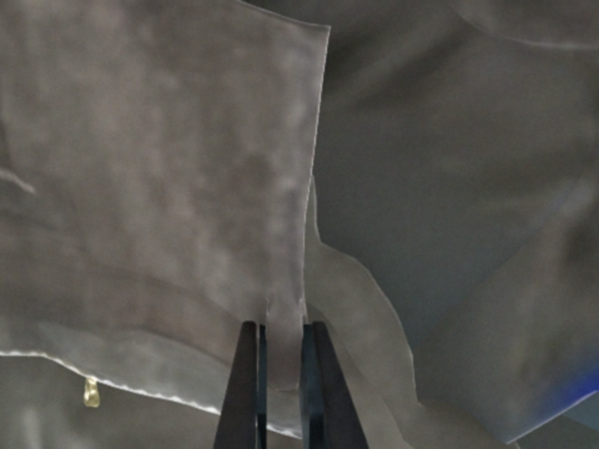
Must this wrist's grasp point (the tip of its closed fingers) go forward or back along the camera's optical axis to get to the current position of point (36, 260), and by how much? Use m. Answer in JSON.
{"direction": "forward", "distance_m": 0.028}

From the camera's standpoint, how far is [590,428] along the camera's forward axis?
1.046 feet

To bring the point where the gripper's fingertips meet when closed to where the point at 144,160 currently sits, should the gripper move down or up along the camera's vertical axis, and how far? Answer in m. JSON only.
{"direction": "up", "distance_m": 0.053}

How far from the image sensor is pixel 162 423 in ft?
0.814

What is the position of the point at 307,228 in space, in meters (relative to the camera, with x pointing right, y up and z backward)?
(0.003, -0.002, -0.232)

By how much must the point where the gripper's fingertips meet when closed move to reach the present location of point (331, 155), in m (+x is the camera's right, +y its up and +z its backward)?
(0.016, 0.063, -0.069)

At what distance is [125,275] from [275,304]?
60mm

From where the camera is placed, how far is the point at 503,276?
0.271 meters

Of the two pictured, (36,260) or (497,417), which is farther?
(497,417)

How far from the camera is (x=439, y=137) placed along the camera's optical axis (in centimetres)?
24.5

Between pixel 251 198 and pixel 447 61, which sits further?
pixel 447 61

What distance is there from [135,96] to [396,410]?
153mm

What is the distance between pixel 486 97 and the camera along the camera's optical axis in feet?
0.785

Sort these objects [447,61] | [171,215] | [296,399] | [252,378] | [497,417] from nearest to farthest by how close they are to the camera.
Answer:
[252,378] < [171,215] < [296,399] < [447,61] < [497,417]

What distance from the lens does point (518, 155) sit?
25.0cm

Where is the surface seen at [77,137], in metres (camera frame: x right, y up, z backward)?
(-0.058, 0.023, -0.168)

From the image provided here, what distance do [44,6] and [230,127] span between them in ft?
0.174

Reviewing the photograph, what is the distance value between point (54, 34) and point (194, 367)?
0.356 feet

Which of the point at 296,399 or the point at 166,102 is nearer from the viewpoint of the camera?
the point at 166,102

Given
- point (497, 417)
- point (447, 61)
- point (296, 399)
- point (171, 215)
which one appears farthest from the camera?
point (497, 417)

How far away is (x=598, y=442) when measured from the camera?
0.324 meters

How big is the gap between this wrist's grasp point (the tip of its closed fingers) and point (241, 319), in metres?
0.018

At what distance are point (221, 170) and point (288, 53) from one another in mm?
33

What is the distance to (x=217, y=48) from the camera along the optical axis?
0.464ft

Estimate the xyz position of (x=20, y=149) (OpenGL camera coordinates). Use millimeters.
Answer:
(-79, 21, -180)

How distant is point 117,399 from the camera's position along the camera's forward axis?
24.5cm

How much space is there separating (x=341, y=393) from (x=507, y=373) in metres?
0.146
